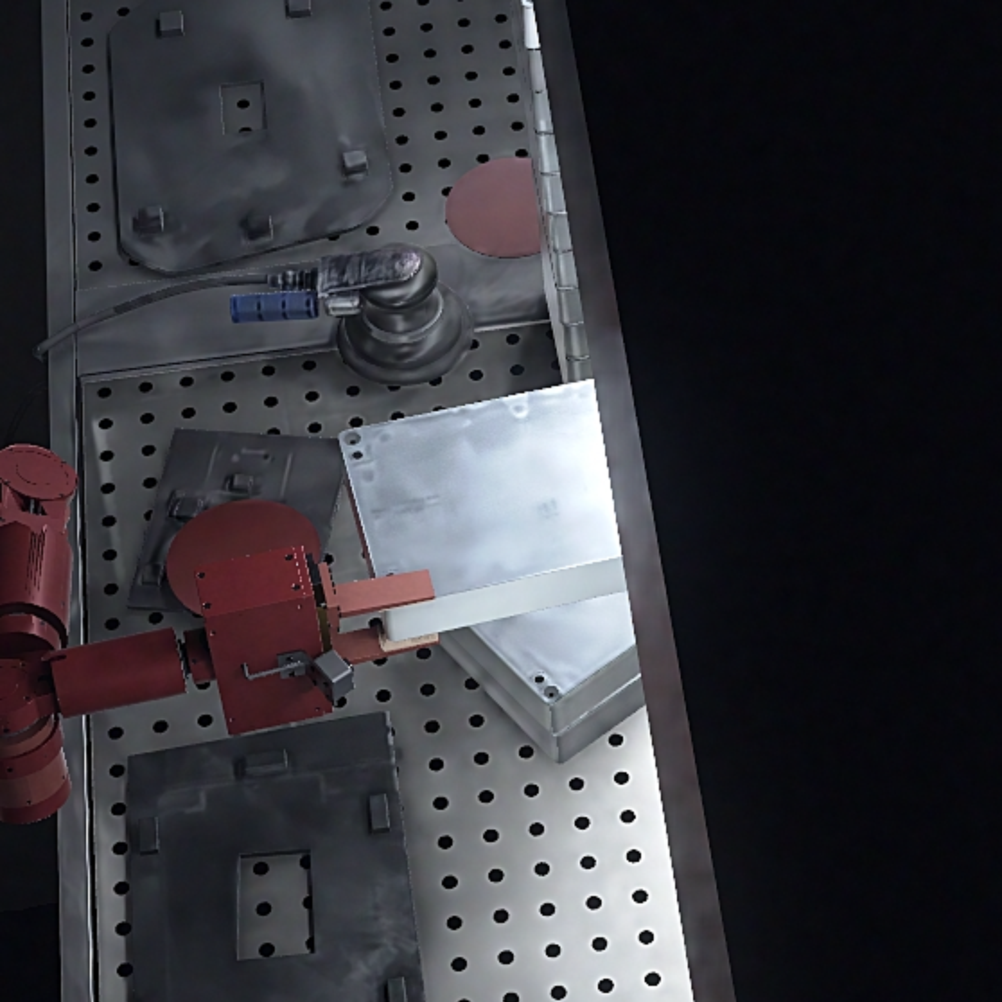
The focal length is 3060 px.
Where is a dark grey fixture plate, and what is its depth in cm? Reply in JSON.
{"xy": [182, 929], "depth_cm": 227.7}
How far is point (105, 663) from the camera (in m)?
2.034
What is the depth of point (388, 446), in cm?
214.8
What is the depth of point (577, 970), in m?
2.255
